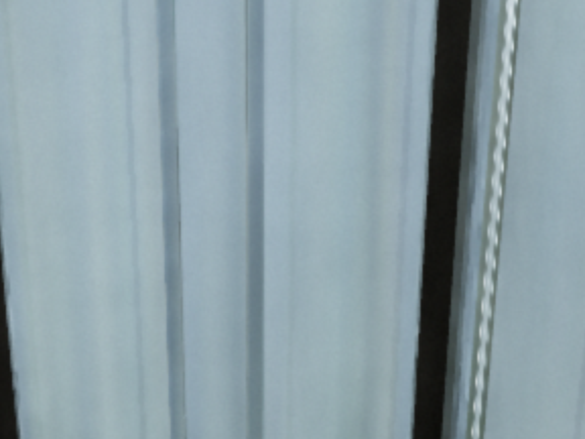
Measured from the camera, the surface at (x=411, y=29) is 152 mm away.
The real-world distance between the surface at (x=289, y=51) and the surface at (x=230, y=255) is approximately 34 mm.
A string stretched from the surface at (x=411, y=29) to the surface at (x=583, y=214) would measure 41 mm.
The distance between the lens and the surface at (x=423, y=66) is 154 mm.
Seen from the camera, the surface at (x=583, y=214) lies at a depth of 164 mm.
